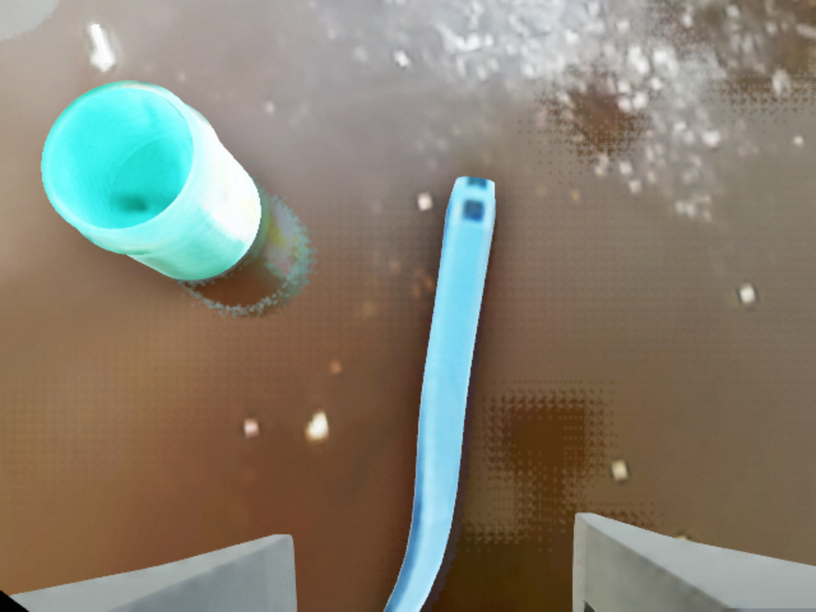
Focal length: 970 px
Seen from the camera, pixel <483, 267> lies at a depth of 22.3cm.
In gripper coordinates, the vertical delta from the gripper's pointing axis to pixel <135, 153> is 4.9cm up.
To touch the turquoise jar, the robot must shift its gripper 5.1cm left, 4.0cm up and 7.6cm forward.
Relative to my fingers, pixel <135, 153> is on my left.
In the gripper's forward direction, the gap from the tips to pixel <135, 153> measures 10.1cm.
